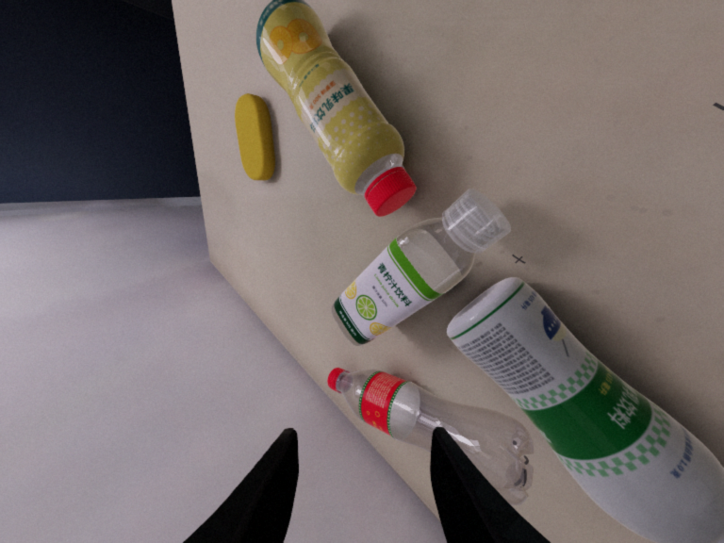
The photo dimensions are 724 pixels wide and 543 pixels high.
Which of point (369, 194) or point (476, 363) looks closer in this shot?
point (476, 363)

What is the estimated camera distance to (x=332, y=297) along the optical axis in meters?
0.35

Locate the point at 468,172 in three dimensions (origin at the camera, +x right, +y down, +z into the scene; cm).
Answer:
(8.2, -7.7, 18.3)

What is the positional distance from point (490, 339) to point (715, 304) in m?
0.11

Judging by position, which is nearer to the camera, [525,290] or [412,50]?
[525,290]

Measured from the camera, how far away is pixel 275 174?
14.15 inches

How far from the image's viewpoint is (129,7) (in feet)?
2.31

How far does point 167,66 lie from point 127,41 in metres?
0.10

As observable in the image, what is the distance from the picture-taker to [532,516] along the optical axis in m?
0.22

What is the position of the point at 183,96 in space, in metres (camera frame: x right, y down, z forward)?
(-0.661, -0.647, 0.875)

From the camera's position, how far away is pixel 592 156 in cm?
13.7

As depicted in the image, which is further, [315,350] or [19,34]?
[19,34]

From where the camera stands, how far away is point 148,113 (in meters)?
0.83

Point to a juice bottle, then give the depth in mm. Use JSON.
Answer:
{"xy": [403, 267], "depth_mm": 177}

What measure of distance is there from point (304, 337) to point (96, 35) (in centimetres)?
107.4

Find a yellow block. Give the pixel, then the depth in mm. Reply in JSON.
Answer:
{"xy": [260, 152], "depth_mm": 334}

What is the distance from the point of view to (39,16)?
0.61 metres

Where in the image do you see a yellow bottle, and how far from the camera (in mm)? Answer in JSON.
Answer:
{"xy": [288, 55], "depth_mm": 194}

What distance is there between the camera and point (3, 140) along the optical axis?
0.66 metres

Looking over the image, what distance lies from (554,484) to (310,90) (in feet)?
1.26
